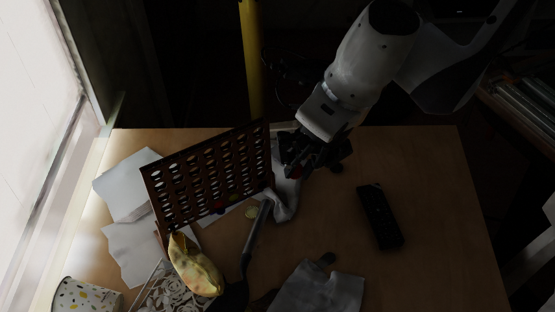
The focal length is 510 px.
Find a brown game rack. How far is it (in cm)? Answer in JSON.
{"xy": [184, 165], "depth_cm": 93.6}
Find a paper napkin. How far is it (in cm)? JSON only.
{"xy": [330, 299], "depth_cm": 95.7}
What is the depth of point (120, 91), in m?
1.503
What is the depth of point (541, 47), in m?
2.383
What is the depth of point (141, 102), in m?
1.776
